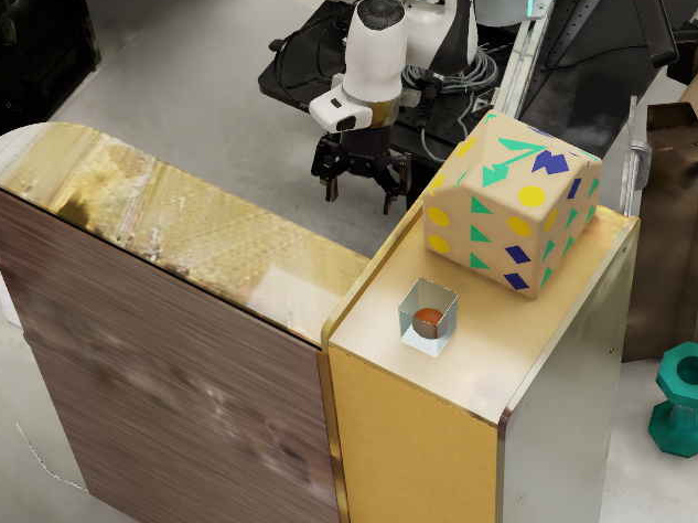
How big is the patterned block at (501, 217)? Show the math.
Physical size ≈ 20.8 cm
Edges: (476, 271), (543, 131)
Size in pixels = √((543 - 476)² + (271 - 131)²) = 155 px
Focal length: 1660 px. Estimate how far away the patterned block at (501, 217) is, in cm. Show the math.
Depth = focal length · physical size / size in pixels = 1660 · 20.8 / 155 = 222.8 cm
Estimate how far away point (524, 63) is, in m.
2.824
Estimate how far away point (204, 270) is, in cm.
230.0
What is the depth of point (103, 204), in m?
2.370
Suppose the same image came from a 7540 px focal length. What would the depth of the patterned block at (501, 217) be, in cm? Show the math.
Depth = focal length · physical size / size in pixels = 7540 · 20.8 / 155 = 1011.8 cm
